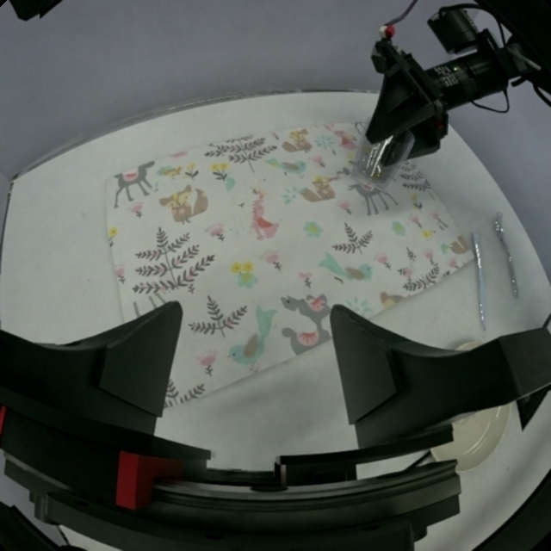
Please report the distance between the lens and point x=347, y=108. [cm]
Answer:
Its depth is about 49.3 centimetres.
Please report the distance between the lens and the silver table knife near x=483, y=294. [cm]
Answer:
Its depth is about 36.5 centimetres.
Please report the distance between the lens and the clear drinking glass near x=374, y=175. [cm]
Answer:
Its depth is about 25.4 centimetres.
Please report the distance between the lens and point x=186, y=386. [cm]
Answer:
Its depth is about 26.9 centimetres.
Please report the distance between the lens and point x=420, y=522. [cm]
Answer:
Its depth is about 2.2 centimetres.
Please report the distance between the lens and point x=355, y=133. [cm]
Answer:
Its depth is about 45.9 centimetres.
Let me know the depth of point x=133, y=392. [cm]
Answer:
Approximately 8.6 centimetres.
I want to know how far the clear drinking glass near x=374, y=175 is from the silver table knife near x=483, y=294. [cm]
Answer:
31.5 centimetres or so.
